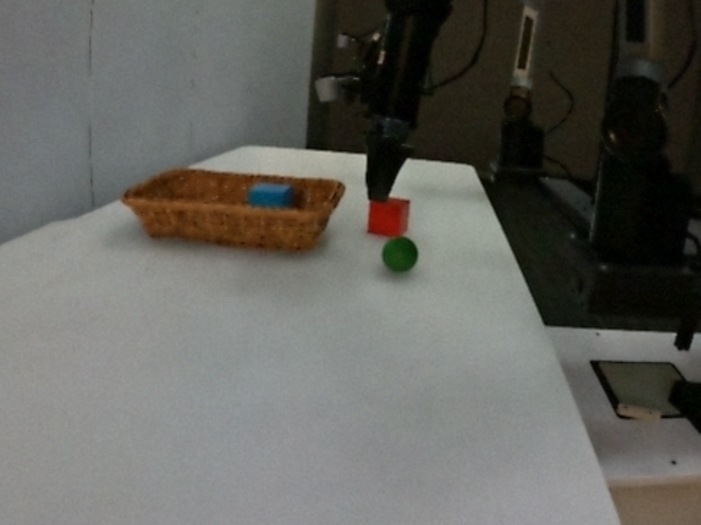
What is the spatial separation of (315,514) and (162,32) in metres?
1.00

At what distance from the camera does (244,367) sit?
401mm

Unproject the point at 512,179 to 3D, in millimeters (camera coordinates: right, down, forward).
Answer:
(343, -174, 1037)

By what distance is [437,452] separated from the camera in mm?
316

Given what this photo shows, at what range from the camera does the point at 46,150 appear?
66.9cm

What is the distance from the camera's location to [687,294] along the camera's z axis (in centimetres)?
41.7

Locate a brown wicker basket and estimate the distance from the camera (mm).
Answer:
(222,211), 615 mm

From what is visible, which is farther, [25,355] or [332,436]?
[25,355]

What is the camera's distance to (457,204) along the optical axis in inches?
38.45

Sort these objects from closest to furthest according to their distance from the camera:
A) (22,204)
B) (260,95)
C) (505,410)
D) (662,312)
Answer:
(505,410) → (662,312) → (22,204) → (260,95)

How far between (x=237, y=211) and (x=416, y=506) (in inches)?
17.04

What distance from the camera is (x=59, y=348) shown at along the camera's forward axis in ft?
1.28

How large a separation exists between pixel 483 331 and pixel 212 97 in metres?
1.04

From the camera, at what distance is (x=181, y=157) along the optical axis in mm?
1145

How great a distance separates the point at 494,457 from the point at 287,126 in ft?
6.09

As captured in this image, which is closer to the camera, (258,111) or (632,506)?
(632,506)

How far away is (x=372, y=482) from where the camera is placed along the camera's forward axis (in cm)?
28.9

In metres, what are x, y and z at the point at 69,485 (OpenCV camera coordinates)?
(-0.167, 0.134, 0.255)
